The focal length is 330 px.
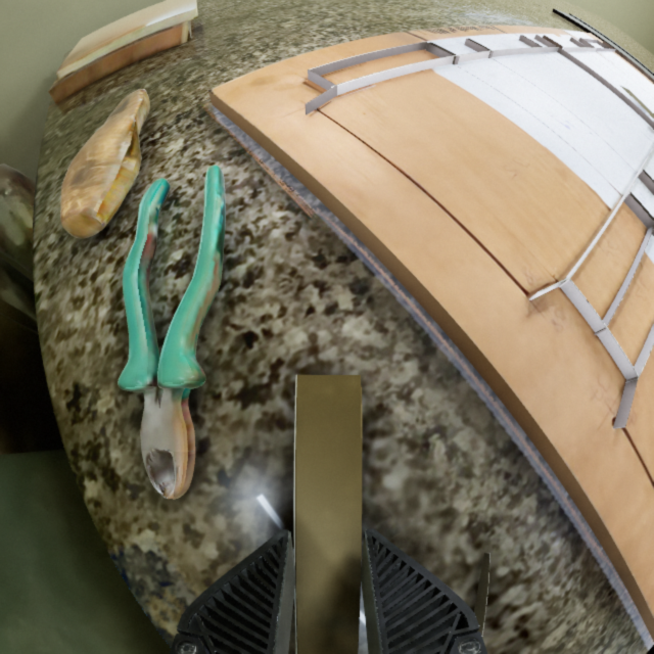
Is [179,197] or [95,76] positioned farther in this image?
[95,76]

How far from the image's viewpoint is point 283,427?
132 millimetres

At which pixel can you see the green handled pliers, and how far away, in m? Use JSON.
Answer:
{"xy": [178, 437], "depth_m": 0.117}

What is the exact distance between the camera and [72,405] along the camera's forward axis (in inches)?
5.27

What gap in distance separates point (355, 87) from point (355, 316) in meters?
0.17

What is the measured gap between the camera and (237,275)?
156 mm

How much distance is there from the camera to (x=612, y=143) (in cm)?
18.5

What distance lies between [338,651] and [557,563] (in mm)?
113

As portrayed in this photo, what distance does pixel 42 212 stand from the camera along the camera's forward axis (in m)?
0.18

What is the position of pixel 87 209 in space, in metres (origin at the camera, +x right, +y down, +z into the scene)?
(-0.135, -0.066, 0.142)

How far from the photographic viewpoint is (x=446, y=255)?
0.14 m

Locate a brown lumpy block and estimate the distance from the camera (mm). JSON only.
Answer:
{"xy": [117, 161], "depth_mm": 161}

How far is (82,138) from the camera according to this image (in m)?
0.21

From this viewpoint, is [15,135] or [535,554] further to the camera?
[15,135]

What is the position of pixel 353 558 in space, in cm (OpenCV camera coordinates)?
(0.9, 8.2, 9.5)

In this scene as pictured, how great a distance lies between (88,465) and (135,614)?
0.926 feet

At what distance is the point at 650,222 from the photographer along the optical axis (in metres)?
0.15

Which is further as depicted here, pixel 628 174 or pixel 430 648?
pixel 628 174

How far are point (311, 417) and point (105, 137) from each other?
21.5cm
